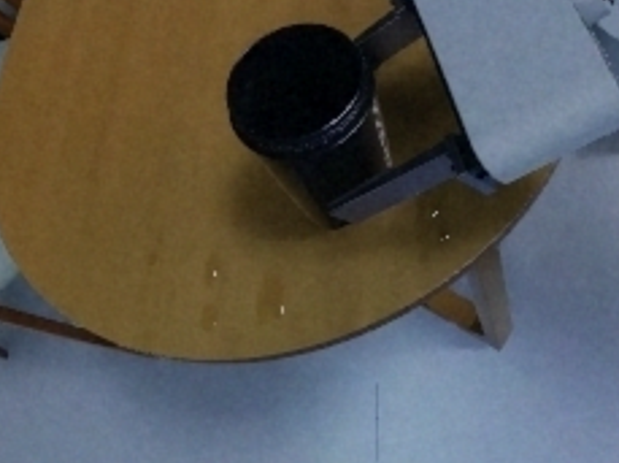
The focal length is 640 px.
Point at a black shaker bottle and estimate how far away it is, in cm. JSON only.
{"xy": [277, 98], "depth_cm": 40.9}
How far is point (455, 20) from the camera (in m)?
0.343
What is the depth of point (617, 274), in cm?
99.9
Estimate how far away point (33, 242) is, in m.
0.527
